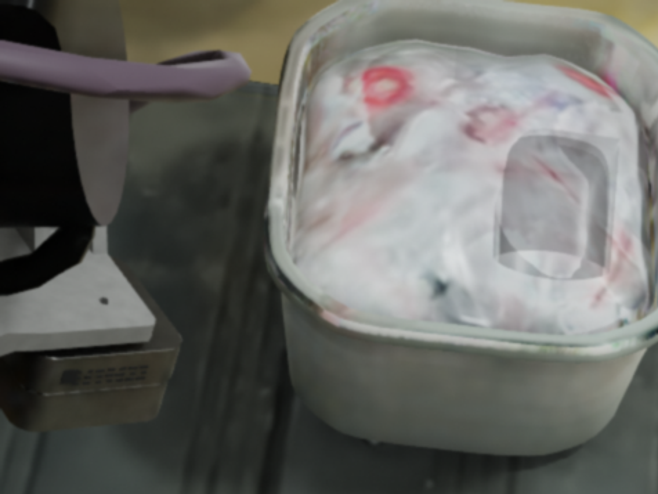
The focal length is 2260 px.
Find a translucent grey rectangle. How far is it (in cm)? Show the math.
Position in the image: (557, 179)
Endpoints: (496, 199), (615, 208)
Size in the image = sqrt((615 - 496)^2 + (208 - 199)^2) = 119 px
Actual size ≈ 3.9 cm
Distance from the camera = focal length * actual size / size in the image = 2260 * 3.9 / 119 = 74.1 cm
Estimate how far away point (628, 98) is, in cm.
80.4
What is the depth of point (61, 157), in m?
0.441
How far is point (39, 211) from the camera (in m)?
0.453
